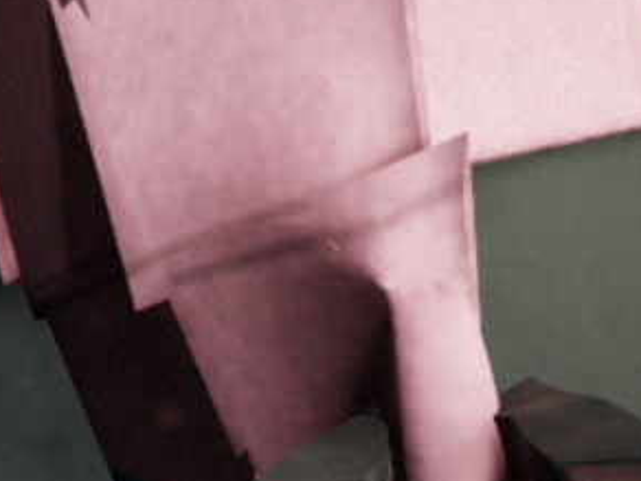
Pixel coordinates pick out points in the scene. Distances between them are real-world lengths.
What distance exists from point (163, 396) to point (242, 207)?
5.2 cm

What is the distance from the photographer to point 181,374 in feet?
0.65

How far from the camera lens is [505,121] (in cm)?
37.6

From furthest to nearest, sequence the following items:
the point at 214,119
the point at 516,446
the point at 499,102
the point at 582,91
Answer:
the point at 582,91 → the point at 499,102 → the point at 214,119 → the point at 516,446

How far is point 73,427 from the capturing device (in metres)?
0.28

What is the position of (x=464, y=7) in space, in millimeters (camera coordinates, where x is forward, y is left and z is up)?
(369, -46, 74)

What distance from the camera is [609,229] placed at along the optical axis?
1.356 ft

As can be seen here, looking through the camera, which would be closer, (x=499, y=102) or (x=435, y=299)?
(x=435, y=299)

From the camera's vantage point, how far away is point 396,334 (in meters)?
0.14

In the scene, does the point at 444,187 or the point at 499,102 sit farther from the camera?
the point at 499,102

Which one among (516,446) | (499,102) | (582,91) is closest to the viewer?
(516,446)

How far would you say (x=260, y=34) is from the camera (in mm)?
178

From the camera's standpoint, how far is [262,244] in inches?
6.65

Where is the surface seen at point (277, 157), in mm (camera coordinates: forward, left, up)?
(170, 6, 12)

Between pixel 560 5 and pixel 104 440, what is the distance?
232mm

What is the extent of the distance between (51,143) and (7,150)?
1.13 inches

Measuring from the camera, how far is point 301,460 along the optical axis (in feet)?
0.43

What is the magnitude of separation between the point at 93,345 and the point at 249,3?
84mm

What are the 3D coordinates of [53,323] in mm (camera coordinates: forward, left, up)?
(248, 56, -18)

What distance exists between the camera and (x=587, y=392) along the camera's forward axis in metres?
0.40

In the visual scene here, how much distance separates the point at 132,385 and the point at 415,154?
91 millimetres

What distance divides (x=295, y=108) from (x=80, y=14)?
0.05m

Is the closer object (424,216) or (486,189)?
(424,216)
